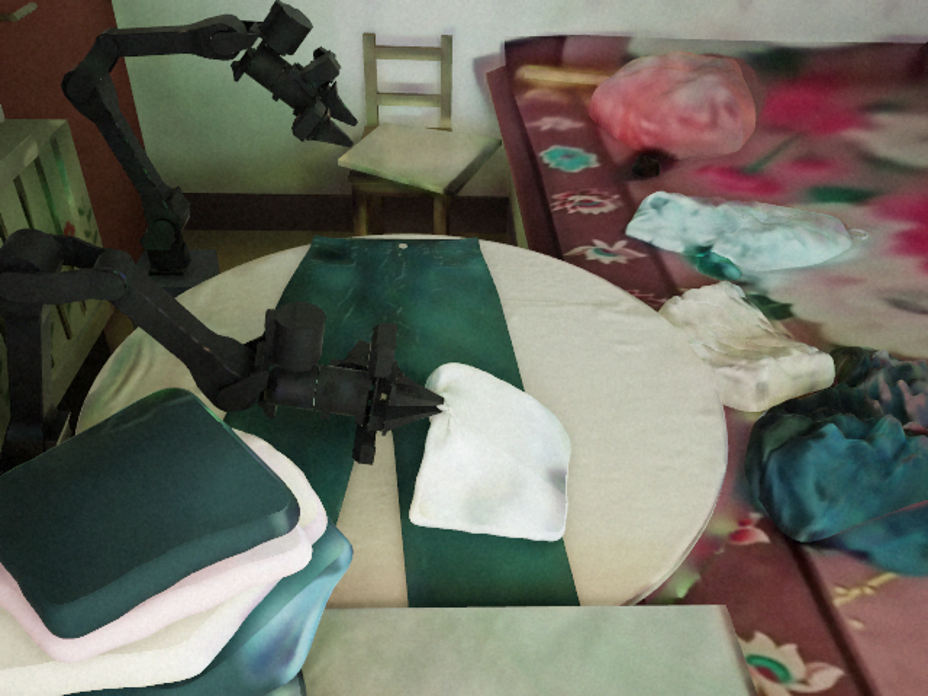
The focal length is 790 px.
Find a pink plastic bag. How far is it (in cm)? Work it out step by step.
Pixel: (688, 99)
Edges: (590, 105), (755, 105)
Apparent size = 755 - 590 = 165 px
True size ~ 46.7 cm
Depth = focal length * true size / apparent size = 790 * 46.7 / 165 = 223.6 cm
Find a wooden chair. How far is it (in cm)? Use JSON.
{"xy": [398, 164], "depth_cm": 254.2}
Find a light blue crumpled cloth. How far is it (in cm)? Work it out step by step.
Pixel: (727, 228)
Edges: (635, 213), (843, 252)
Apparent size = sqrt((843 - 635)**2 + (252 - 213)**2) = 212 px
True size ~ 45.7 cm
Depth = focal length * true size / apparent size = 790 * 45.7 / 212 = 170.3 cm
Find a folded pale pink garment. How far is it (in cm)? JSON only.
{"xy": [280, 557], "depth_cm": 61.7}
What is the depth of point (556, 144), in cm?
218.7
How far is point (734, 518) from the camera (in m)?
1.112
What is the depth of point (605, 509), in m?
1.051
